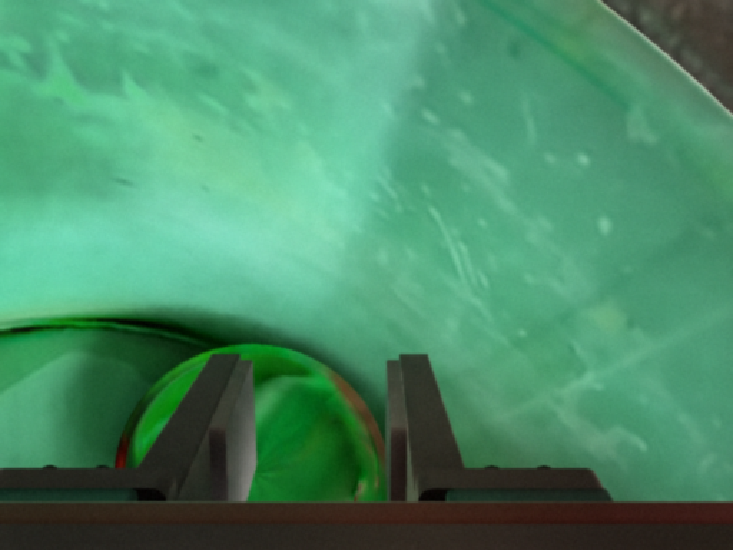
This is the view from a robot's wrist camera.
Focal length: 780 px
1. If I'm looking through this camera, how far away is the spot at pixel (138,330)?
I'd estimate 31.8 cm.
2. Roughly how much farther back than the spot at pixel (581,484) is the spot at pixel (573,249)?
8.2 cm.
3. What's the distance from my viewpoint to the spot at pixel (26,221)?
The spot at pixel (26,221) sits about 25.9 cm away.
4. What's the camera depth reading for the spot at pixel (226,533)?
Depth: 9.6 cm.
